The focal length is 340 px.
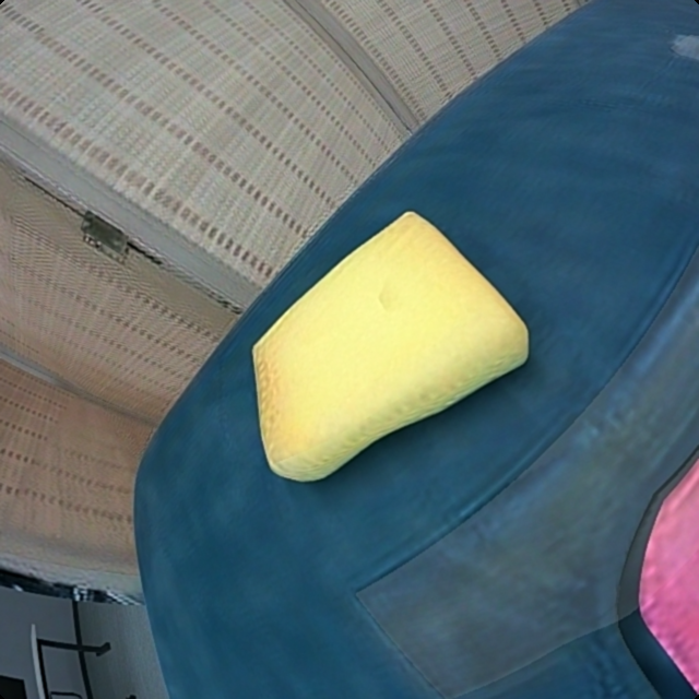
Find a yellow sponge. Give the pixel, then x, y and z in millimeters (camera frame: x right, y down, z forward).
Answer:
[438,312], at (25, -10, 92)

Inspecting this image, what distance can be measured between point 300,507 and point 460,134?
22.5cm

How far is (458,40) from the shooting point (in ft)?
1.34

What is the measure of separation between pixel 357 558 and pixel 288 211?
1.134 ft

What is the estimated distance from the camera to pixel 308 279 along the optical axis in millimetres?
206

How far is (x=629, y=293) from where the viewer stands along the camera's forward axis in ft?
0.28

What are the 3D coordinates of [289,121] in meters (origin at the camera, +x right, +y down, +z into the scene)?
(-0.074, -0.282, 0.350)

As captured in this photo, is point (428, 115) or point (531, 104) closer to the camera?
point (531, 104)

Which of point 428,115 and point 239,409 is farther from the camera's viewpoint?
point 428,115

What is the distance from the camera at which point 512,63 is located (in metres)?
0.17

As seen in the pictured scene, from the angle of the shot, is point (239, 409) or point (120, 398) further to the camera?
point (120, 398)

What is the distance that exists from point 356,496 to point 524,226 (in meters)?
0.13

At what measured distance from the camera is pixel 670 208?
0.08 metres

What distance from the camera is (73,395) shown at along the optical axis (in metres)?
0.51

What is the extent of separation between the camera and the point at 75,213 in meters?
0.20

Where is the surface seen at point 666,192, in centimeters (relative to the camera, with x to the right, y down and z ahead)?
(12.5, -6.2, 8.1)

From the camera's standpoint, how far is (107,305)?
0.30 metres

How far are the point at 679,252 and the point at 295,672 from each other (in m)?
0.22
